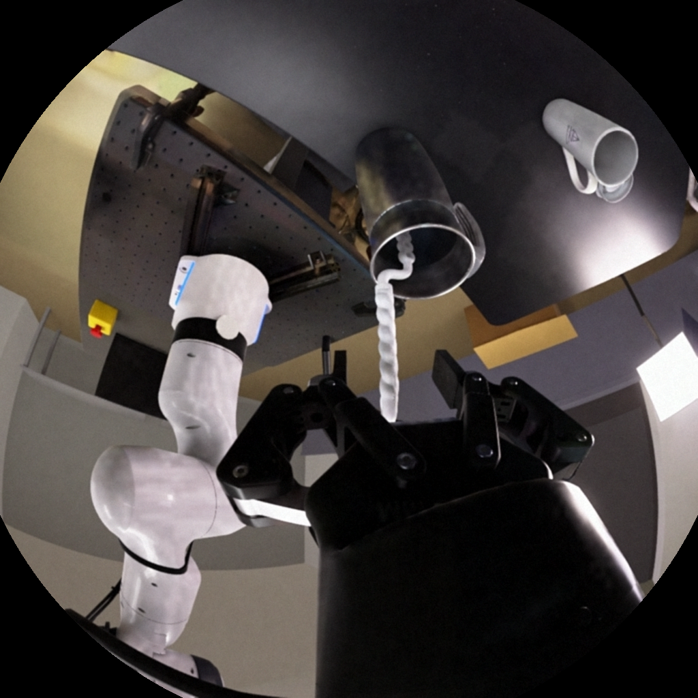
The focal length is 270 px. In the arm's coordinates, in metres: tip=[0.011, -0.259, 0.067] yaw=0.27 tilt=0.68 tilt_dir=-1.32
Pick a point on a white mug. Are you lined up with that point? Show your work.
White mug: at (554, 130)
Going straight down, the gripper lands at: (389, 353)
Gap right in the picture ≈ 0.246 m
Gap up in the picture ≈ 0.123 m
Picture right, in the arm's axes = (cos(yaw), sin(yaw)) = (cos(0.27), sin(0.27)) = (0.964, 0.267)
Picture up, in the arm's axes = (-sin(yaw), cos(yaw)) = (-0.267, 0.964)
Move = gap right * picture right + gap up * picture up = 0.246 * (0.964, 0.267) + 0.123 * (-0.267, 0.964) = (0.204, 0.184) m
New position = tip + move = (0.011, -0.259) + (0.204, 0.184) = (0.215, -0.075) m
Distance to move = sqrt(0.204^2 + 0.184^2) = 0.275 m
Lined up (within 0.02 m)? 0.275 >= 0.02, so no
